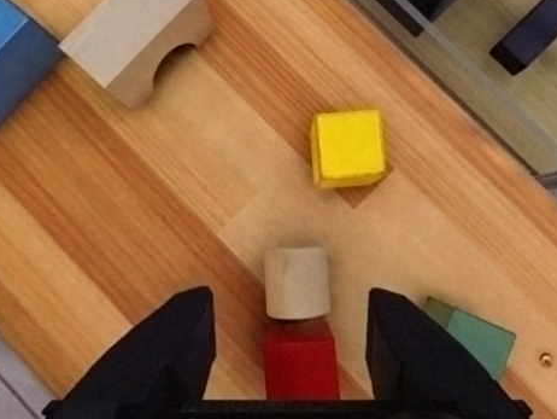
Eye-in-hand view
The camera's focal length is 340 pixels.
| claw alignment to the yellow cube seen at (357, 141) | 2.9 centimeters to the right, 5.6 centimeters up. |
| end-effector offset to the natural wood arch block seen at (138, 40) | 6.8 centimeters to the left, 9.9 centimeters up, 6.3 centimeters forward. |
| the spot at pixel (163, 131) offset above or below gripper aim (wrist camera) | 6.0 centimeters up. |
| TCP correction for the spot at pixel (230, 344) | 3.0 centimeters to the left, 4.4 centimeters down. |
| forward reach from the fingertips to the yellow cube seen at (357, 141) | 5.0 centimeters. |
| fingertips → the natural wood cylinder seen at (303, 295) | 3.2 centimeters. |
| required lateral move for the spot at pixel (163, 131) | Left. |
